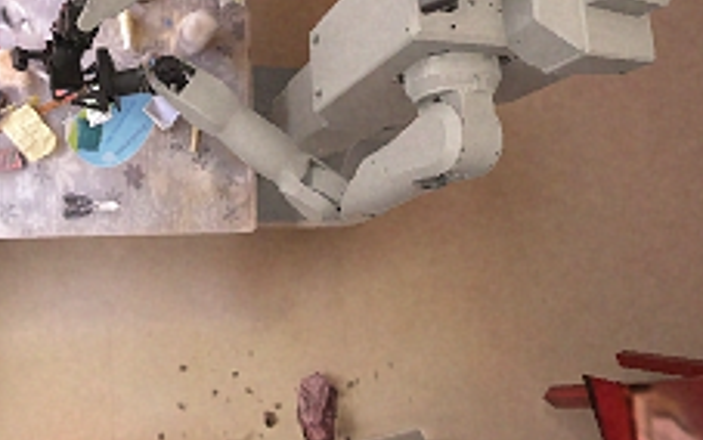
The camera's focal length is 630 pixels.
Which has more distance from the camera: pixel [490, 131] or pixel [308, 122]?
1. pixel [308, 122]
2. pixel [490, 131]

1.

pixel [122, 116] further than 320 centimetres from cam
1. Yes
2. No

2.

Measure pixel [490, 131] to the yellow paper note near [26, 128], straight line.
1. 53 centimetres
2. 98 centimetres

2.

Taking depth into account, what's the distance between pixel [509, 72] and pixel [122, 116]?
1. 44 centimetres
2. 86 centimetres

2.

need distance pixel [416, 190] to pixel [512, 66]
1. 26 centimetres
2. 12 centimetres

1.

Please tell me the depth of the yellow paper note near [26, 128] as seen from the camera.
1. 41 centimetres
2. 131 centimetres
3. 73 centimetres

2.

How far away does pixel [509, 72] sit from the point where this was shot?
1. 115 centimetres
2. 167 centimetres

1.

